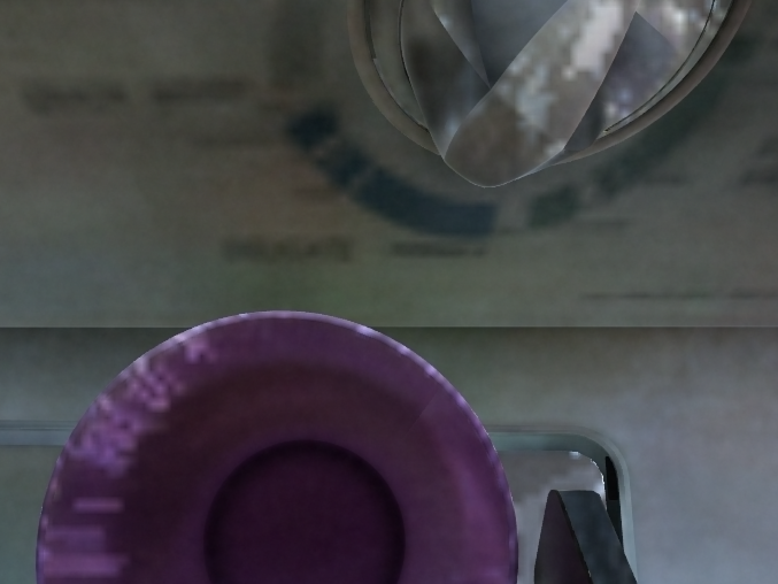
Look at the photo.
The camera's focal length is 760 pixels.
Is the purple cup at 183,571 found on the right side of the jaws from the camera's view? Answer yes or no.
no

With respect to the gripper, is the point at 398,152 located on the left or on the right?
right

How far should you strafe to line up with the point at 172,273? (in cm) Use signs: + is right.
-3.0

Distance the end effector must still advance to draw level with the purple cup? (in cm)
3.1

